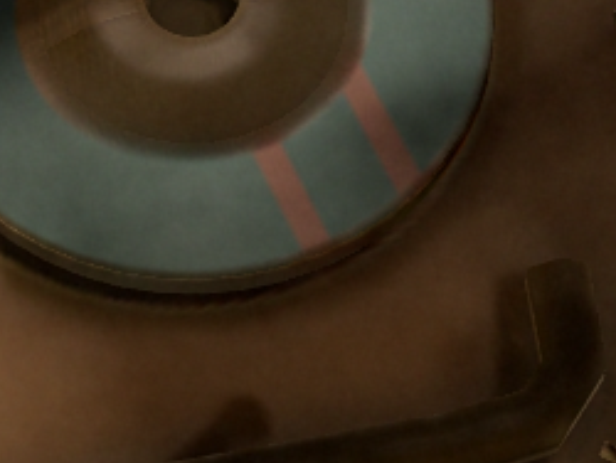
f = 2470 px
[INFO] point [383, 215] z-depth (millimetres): 391
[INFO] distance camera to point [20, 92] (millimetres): 401
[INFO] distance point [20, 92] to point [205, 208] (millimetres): 37
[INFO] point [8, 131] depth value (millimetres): 398
